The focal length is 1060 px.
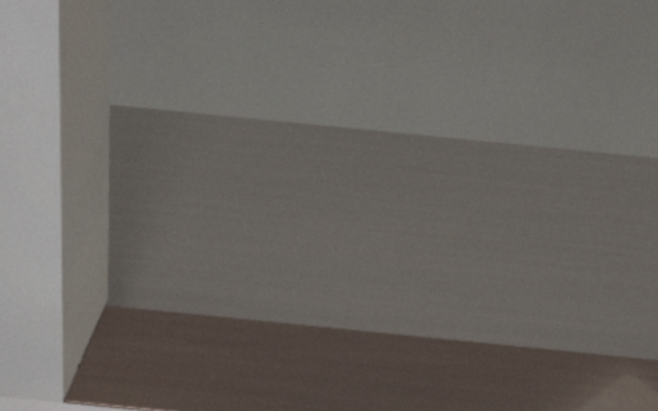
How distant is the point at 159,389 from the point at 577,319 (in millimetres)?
378

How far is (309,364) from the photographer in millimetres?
651

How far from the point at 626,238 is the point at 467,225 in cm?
15.1

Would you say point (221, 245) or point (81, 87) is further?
point (221, 245)

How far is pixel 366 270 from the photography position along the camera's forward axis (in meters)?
0.886

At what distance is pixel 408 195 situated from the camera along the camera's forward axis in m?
1.043

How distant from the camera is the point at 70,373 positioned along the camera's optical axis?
603mm

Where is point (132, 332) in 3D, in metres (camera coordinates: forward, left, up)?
(0.665, 0.125, -0.080)

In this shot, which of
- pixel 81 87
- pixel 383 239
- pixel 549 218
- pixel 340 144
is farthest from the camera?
pixel 340 144

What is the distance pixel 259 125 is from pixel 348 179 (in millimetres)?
168

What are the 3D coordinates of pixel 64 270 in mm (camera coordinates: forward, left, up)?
(564, 142, -35)

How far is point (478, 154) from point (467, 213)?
0.166 metres

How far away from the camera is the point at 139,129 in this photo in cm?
113.7

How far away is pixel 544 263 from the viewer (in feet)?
3.057

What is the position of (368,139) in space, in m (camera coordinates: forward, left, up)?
(1.178, -0.043, 0.074)

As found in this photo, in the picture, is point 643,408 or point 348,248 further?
point 348,248

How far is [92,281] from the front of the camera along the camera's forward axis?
642mm

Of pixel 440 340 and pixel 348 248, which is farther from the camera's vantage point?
pixel 348 248

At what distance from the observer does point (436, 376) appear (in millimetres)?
653

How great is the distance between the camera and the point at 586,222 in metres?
1.023

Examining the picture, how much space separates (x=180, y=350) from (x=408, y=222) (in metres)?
0.378

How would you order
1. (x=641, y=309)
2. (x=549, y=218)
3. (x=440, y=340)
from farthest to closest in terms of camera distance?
1. (x=549, y=218)
2. (x=641, y=309)
3. (x=440, y=340)

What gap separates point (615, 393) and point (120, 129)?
653mm
